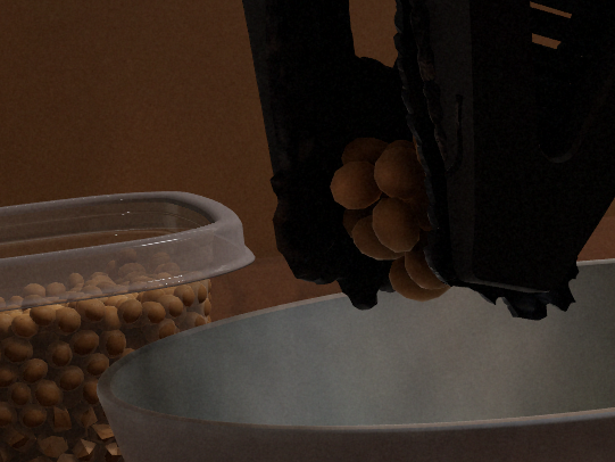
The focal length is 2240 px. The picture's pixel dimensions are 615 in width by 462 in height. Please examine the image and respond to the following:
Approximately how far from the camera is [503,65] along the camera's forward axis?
25.3 cm

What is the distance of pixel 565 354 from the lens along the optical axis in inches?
13.91

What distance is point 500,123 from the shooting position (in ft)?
0.835

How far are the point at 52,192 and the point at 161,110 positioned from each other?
6.9 cm

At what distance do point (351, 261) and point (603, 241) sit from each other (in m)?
0.789

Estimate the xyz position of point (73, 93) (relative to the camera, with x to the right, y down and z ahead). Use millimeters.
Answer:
(-117, -69, 1128)

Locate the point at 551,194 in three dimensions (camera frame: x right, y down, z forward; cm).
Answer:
(2.9, -0.4, 26.1)

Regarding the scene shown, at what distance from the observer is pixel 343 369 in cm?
34.8

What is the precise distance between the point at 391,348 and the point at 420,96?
0.099 metres

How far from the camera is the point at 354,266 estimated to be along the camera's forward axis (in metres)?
0.282

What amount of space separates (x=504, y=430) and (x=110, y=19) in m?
0.900

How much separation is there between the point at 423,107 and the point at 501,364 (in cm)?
10.3

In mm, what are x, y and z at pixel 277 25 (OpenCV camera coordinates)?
(-4, -25, 270)

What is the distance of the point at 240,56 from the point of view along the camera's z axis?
1131mm

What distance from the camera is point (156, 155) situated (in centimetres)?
113.6

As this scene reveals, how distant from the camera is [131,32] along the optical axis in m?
1.125

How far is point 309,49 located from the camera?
273mm
